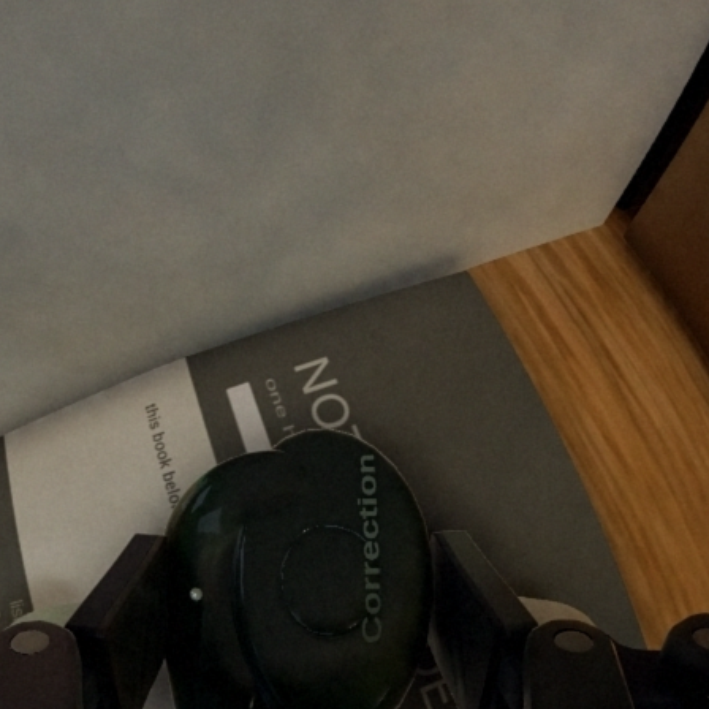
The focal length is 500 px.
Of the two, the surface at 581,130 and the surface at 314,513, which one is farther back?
The surface at 581,130
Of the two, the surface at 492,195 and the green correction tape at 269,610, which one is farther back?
The surface at 492,195
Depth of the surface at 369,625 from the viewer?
About 7.5 centimeters
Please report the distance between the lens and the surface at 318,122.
About 8.1 centimeters
